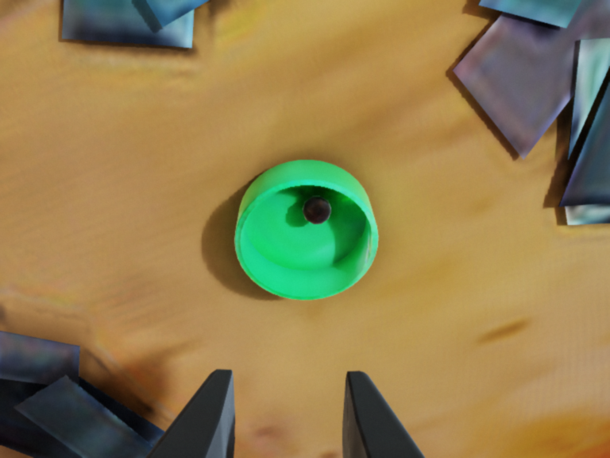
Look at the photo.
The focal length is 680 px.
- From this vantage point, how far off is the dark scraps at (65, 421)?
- Depth: 17.3 cm.
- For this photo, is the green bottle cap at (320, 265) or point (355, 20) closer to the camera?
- Point (355, 20).
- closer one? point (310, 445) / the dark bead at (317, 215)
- The dark bead at (317, 215), I think.
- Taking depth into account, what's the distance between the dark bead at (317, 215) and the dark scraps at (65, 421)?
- I get 8.8 cm.
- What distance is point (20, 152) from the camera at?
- Close to 14.1 cm.
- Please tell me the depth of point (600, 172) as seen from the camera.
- Point (600, 172) sits about 14.3 cm away.
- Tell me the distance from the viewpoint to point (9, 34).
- Roughly 12.9 cm.
